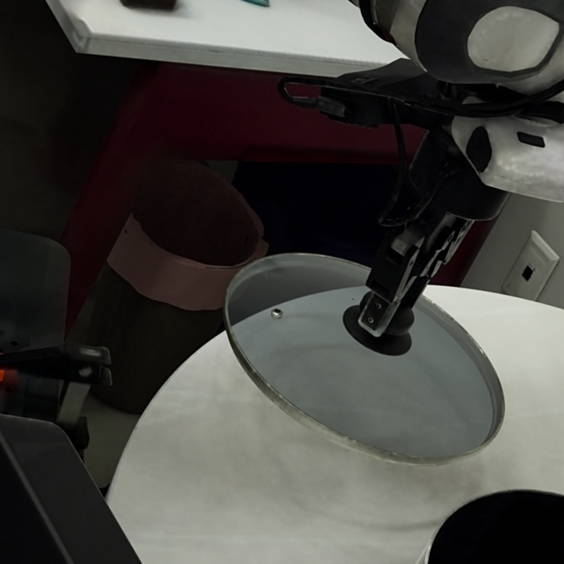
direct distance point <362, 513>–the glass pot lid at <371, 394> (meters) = 0.10
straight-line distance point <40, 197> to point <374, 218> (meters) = 0.69
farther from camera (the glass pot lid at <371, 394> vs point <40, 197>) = point <40, 197>
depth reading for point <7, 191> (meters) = 2.43
